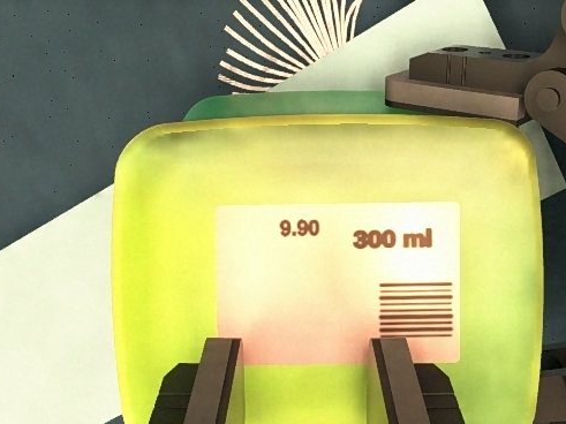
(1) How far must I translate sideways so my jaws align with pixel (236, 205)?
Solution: 1.4 centimeters to the left.
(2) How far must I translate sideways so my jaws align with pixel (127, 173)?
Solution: 3.6 centimeters to the left.
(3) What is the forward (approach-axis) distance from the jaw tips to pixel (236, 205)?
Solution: Approx. 2.2 centimeters.
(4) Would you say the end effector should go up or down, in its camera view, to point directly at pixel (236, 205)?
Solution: Up.
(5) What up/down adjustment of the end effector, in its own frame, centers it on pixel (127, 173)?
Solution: 3.6 centimeters up.
